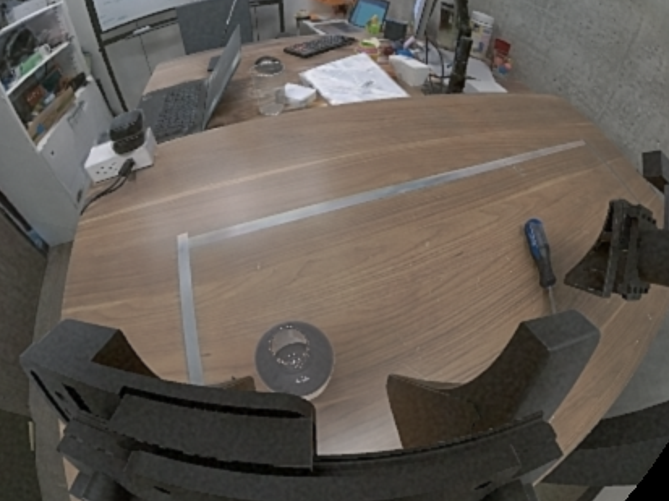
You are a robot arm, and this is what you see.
What distance is the grey bottle from the robot's fingertips?
A) 41.1 cm B) 25.3 cm C) 15.5 cm
Answer: C
Quick sanity check: is the spot at pixel <345, 169> closer than 20 cm to the end effector tips?
A) No B) Yes
Answer: A
Is the gap between the fingertips and the spot at pixel <204, 313> smaller than 10 cm?
A) No B) Yes
Answer: A
Sideways, where's the spot at pixel <564, 423> compared to the fingertips?
A) left: 31.4 cm B) right: 31.4 cm
Answer: B
For the hand to aim right at the spot at pixel <564, 423>, up or down according to its camera?
A) up B) down
Answer: B
